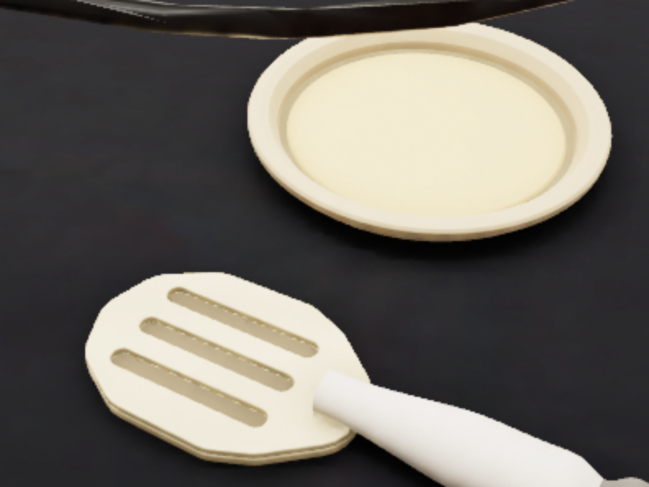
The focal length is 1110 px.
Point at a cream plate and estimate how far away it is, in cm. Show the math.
Pixel: (487, 156)
Edge pixels: (255, 151), (609, 118)
Span in pixels = √((609 - 255)² + (151 - 118)²) = 356 px
Actual span ≈ 12.7 cm
Depth = focal length × actual span / span in pixels = 1110 × 12.7 / 356 = 39.6 cm
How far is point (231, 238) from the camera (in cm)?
37.3
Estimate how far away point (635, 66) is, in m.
0.443
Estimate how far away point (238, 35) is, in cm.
26.9
